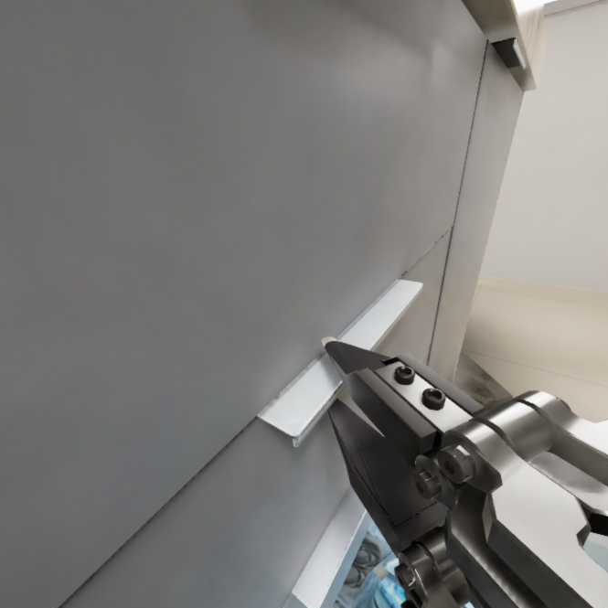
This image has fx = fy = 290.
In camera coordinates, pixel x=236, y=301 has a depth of 3.3 in.
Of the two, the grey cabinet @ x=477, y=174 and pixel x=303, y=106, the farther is the grey cabinet @ x=477, y=174.
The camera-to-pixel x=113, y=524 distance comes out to 2.5 in.
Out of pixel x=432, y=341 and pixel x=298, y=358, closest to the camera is pixel x=298, y=358.
